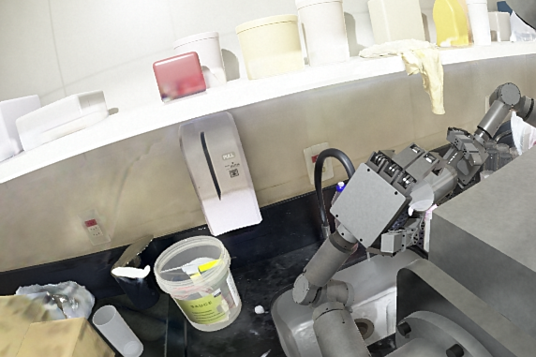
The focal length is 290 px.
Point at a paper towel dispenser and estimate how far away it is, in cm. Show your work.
Pixel: (233, 195)
Edges: (191, 181), (247, 164)
Apparent span = sqrt((247 - 191)**2 + (181 - 164)**2) = 59 px
Physical span ~ 14.2 cm
Distance = focal length * physical span / apparent span = 290 * 14.2 / 59 = 69.8 cm
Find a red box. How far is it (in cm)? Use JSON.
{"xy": [170, 82], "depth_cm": 47.6}
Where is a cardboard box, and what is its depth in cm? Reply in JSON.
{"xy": [73, 355], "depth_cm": 37.1}
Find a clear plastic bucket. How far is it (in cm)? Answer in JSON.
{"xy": [213, 311], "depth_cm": 59.3}
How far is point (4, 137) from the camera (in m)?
0.368
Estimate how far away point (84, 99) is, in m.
0.450
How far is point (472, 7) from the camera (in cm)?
61.8
